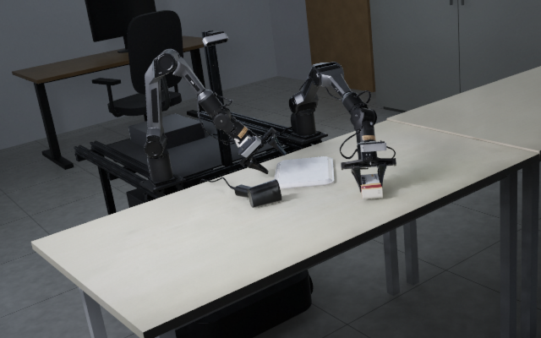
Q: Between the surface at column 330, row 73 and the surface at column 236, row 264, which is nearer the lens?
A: surface at column 236, row 264
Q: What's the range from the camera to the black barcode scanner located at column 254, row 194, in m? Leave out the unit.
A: 1.95
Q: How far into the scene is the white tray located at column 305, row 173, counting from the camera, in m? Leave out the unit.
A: 2.16
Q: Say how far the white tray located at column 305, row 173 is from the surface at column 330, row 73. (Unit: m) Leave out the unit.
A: 0.34
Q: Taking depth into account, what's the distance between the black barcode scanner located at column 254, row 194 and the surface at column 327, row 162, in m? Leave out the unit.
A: 0.39
